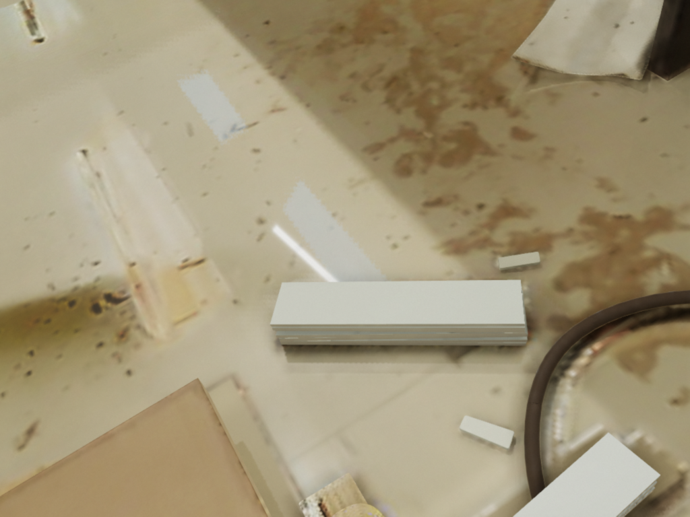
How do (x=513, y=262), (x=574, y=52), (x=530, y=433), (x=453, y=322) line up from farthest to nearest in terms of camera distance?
(x=574, y=52)
(x=513, y=262)
(x=453, y=322)
(x=530, y=433)

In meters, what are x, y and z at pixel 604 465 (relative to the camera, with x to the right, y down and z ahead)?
(0.111, 0.088, 0.282)

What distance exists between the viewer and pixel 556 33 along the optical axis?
0.481 meters

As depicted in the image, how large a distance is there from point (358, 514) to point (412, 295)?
0.115m

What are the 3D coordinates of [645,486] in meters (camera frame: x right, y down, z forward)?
(0.125, 0.094, 0.274)

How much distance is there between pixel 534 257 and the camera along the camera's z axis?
0.371m

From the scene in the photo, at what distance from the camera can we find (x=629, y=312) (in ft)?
1.103

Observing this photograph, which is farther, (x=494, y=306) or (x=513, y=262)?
(x=513, y=262)

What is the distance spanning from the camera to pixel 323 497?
0.297 meters

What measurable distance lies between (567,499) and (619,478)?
0.081ft

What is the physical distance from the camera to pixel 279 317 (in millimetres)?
353

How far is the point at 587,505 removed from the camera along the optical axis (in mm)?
271

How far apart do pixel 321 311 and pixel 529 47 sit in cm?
25.7

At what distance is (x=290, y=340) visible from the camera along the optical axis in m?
0.360

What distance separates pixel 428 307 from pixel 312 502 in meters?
0.111

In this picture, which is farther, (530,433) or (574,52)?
(574,52)

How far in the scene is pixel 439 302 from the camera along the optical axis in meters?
0.342

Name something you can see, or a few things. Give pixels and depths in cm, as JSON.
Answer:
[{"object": "dark cord", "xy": [581, 330], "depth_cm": 33.4}, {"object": "small white block", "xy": [486, 430], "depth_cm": 31.4}]
